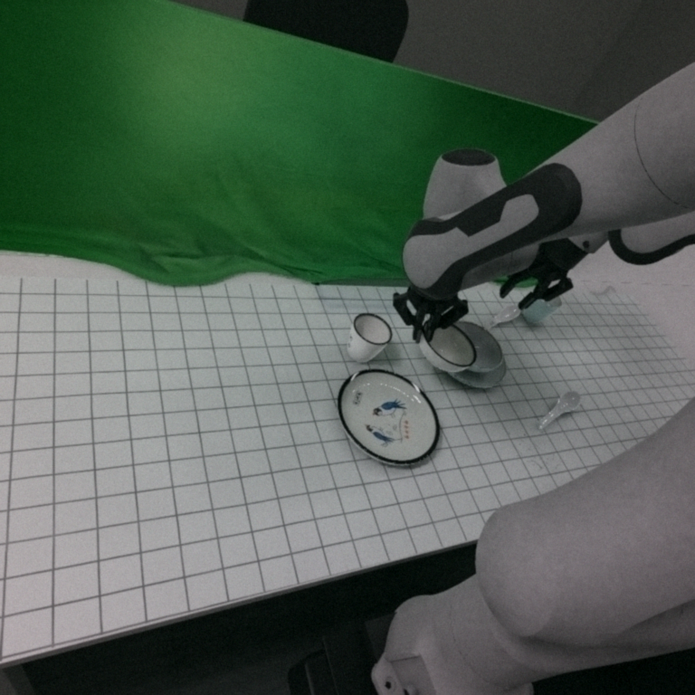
The camera is separated from the white plate at pixel (391, 404) by 917 millimetres.
In the real scene, the surface at (54, 303) and the white cup at pixel (365, 328) are separated by 515 millimetres, point to point.
From where the picture was taken, the plain pale spoon at pixel (571, 404) is about 1085 millimetres away.
Between the white cup at pixel (365, 328) and the surface at (455, 604), the more distant from the lens is the white cup at pixel (365, 328).
Of the surface at (54, 303) and the surface at (400, 155), nearest the camera position is the surface at (54, 303).
In this image, the depth of the surface at (455, 472) is roughly 878 millimetres.
The camera depth at the surface at (197, 548) is 656 millimetres.
Of the surface at (459, 275) and the surface at (197, 50), the one sitting further away is the surface at (197, 50).
